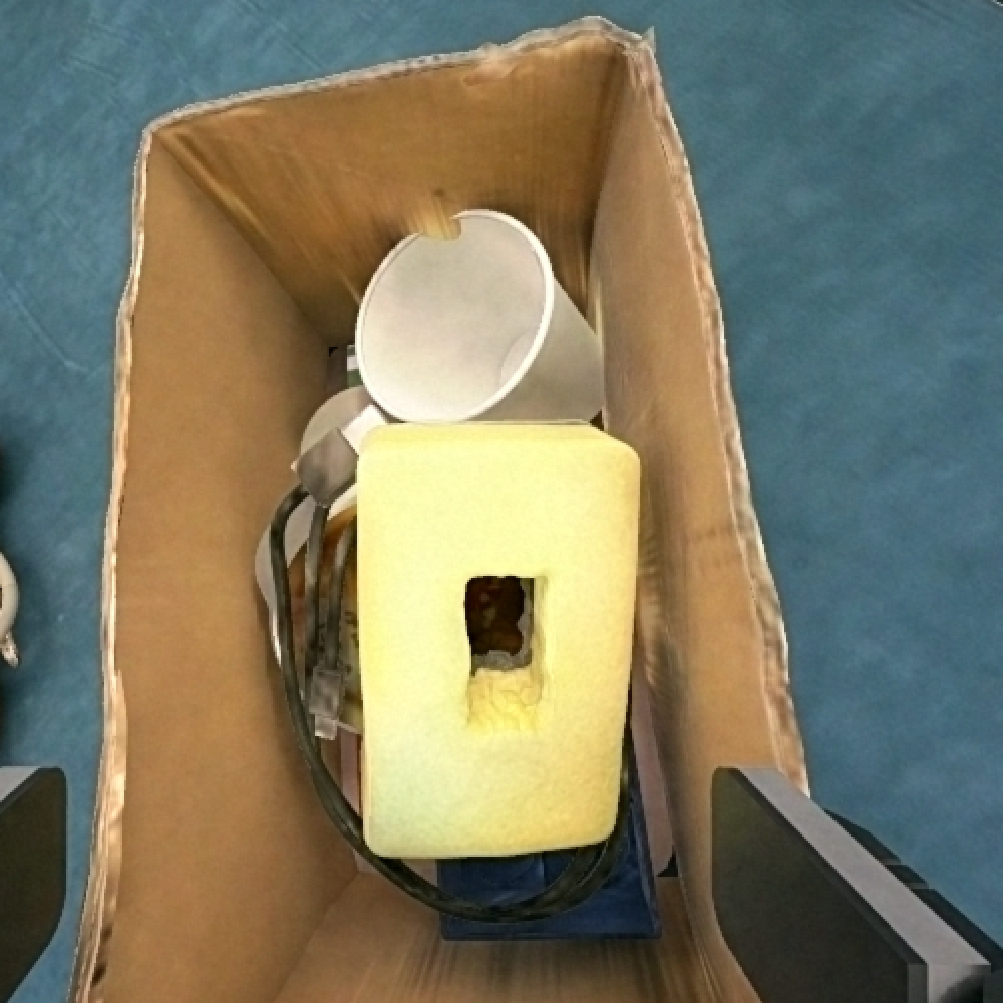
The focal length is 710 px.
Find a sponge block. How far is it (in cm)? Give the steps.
Location: (460, 777)
Opposite edges: (498, 421), (498, 856)
Size in the image = 856 − 421 = 435 px
True size ≈ 11.3 cm
Distance from the camera = focal length × true size ÷ size in the image = 710 × 11.3 ÷ 435 = 18.4 cm
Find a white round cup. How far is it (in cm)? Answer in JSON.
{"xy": [474, 329], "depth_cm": 28.8}
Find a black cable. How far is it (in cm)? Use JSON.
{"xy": [327, 458], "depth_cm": 19.9}
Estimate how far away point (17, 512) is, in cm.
35.3
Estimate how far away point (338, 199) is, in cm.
22.7
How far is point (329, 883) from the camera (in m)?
0.25
